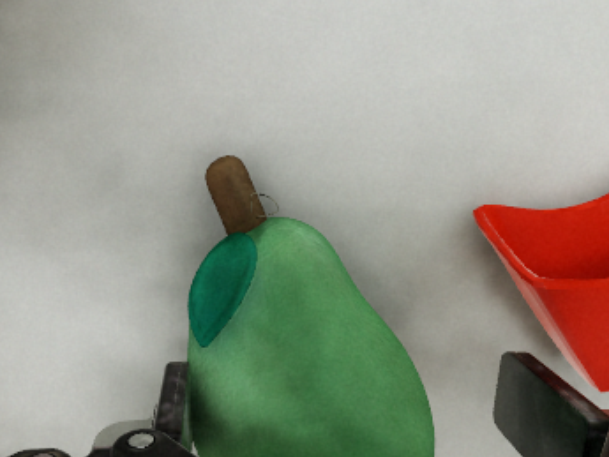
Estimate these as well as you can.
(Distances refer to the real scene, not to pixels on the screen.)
How far is pixel (x=173, y=122) located from pixel (x=80, y=48)?
I get 3.0 cm.
Length of the straight line joining pixel (x=597, y=120) and pixel (x=415, y=253)?
I'd say 5.9 cm.
Find the distance between pixel (x=597, y=120) and the camera.
18.4 cm from the camera.
Estimate how far from the lens pixel (x=80, y=48) is.
Pixel (x=80, y=48) sits about 14.5 cm away.
Find which of pixel (x=415, y=253) and pixel (x=173, y=122) lies farther from the camera.
That's pixel (x=415, y=253).
